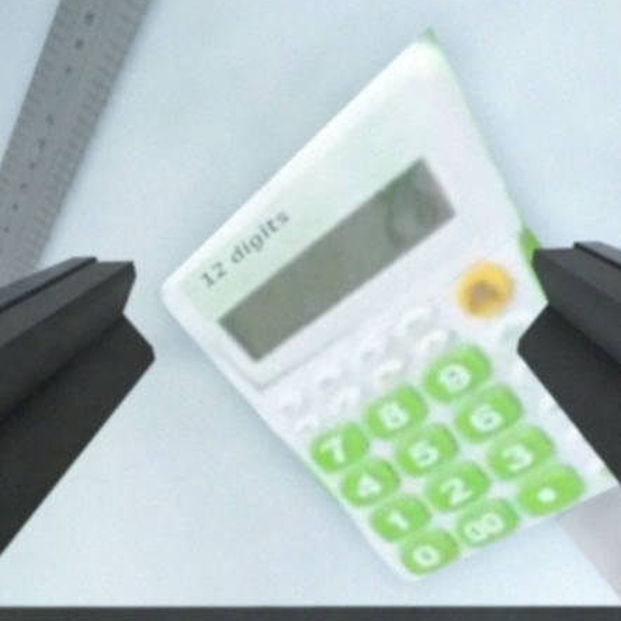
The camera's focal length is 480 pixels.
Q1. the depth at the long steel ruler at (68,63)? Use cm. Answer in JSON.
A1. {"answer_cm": 21.0}

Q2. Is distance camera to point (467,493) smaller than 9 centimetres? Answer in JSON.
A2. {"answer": false}

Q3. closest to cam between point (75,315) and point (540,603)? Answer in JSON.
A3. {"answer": "point (75,315)"}

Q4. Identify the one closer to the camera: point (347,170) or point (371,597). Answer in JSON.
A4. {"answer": "point (347,170)"}

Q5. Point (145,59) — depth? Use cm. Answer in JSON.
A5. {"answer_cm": 20.6}

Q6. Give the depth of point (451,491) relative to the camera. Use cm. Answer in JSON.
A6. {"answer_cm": 16.4}

